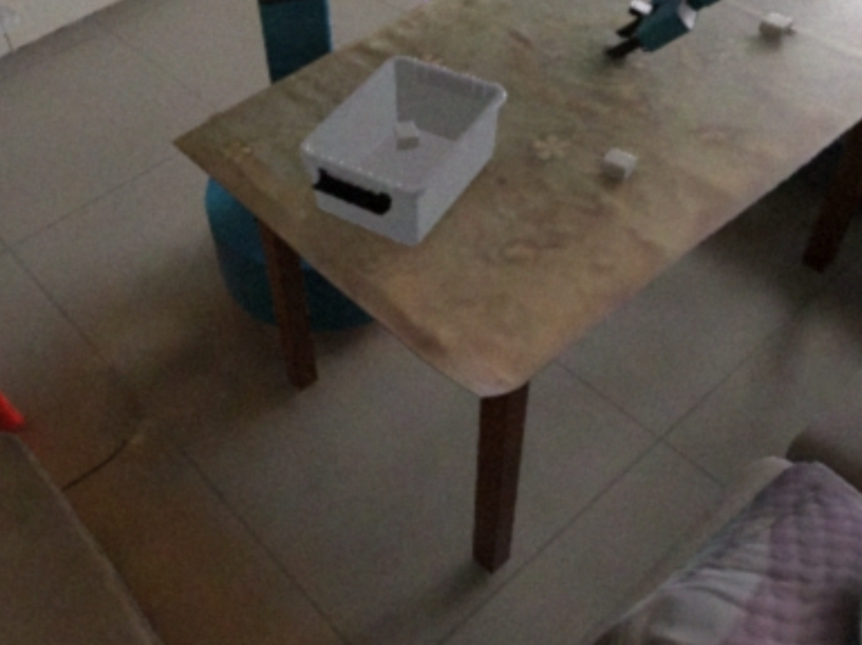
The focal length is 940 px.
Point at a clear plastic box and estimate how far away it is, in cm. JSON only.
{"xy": [354, 175], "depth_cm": 142.3}
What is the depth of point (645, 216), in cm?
148.0
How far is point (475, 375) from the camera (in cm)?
129.2
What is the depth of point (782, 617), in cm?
123.0
